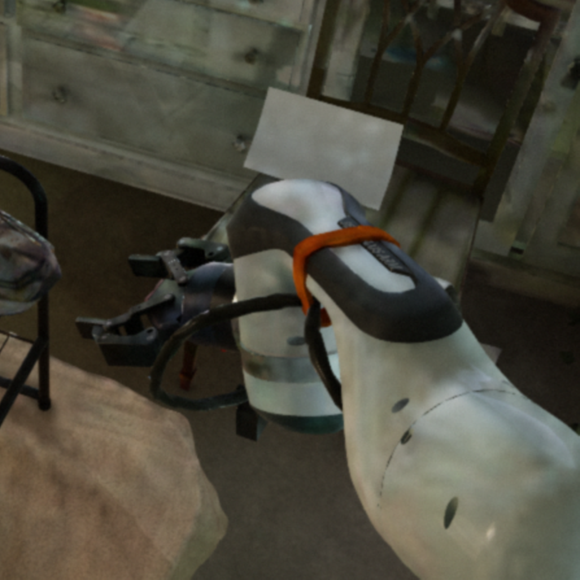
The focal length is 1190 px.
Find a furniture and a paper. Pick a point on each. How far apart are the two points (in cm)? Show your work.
Furniture: at (410, 217), depth ~ 228.0 cm
Paper: at (293, 125), depth ~ 240.9 cm
Gap in the image plane ~ 28.5 cm
Depth gap = 240.9 - 228.0 = 12.9 cm
Straight-line distance = sqrt(gap in the image plane**2 + depth gap**2) = sqrt(28.5**2 + 12.9**2) = 31.3 cm
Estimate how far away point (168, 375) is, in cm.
255.1
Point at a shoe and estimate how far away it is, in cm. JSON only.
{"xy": [7, 273], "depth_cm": 118.9}
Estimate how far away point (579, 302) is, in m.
2.77
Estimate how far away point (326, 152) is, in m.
2.38
